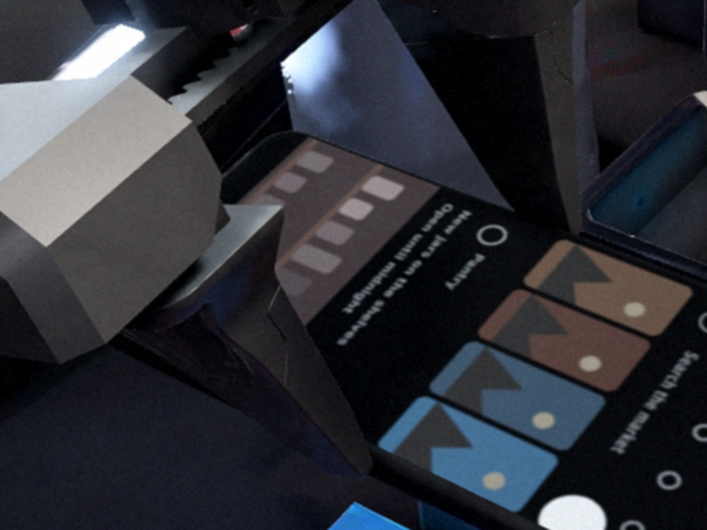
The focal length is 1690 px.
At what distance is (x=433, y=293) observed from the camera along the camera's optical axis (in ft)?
1.186

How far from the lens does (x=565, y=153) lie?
36.3 centimetres

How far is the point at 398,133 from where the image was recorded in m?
0.523

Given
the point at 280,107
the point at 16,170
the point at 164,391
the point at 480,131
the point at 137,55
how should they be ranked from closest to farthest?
the point at 16,170, the point at 137,55, the point at 480,131, the point at 164,391, the point at 280,107

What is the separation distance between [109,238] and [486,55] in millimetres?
128

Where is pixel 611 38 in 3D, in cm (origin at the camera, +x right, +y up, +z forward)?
(10.0, 8.8, 65.6)

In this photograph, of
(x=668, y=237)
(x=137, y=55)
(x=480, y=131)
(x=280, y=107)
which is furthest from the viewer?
(x=280, y=107)

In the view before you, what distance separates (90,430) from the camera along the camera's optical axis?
0.517 metres

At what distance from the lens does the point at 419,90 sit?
1.677ft

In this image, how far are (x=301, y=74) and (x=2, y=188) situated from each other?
28.6 centimetres

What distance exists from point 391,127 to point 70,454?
5.49 inches

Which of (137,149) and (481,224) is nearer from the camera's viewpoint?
(137,149)

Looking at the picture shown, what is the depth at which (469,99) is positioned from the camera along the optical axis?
0.369 m

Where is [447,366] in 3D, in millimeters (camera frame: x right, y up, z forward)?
(19, -21, 346)

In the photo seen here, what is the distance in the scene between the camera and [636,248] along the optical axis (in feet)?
1.514

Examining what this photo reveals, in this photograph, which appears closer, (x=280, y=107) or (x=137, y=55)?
(x=137, y=55)

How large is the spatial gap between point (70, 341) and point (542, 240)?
14.2 centimetres

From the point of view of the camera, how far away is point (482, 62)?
1.183 ft

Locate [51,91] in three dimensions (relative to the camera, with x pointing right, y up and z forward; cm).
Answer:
(-5.0, 2.9, 28.0)

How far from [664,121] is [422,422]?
0.202 metres

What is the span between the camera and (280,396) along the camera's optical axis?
0.312m

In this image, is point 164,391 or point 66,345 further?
point 164,391

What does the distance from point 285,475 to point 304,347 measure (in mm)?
190
